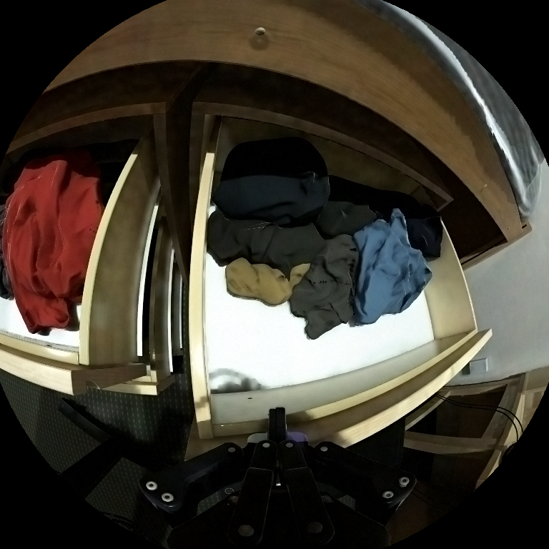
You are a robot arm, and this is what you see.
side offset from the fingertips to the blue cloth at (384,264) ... 7.4in to the right
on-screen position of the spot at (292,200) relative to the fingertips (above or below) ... above
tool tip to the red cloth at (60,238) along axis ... 1.5in
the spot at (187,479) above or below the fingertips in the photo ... below
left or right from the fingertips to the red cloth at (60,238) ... left
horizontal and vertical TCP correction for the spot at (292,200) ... 1.0in to the right, 8.9in up
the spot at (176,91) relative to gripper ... 6.2in to the left, 15.7in up, 2.4in forward
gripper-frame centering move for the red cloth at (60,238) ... 12.0in to the left, 6.3in up
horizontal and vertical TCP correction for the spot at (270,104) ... 0.3in to the left, 14.3in up
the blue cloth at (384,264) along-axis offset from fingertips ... 7.2in
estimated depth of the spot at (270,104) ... 9.0in
